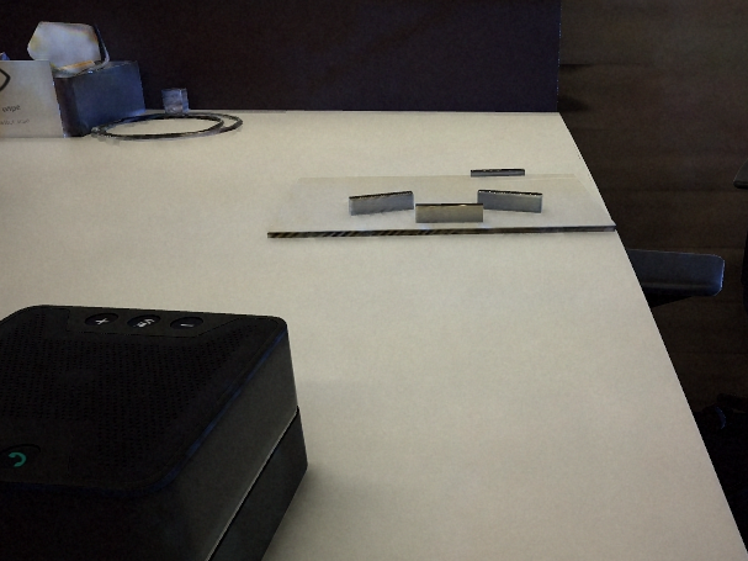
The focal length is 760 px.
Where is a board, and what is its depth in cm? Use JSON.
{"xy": [324, 197], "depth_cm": 73.4}
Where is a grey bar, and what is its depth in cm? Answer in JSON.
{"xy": [387, 200], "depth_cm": 68.4}
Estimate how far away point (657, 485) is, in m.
0.324
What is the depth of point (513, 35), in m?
1.228
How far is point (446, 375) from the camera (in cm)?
41.5
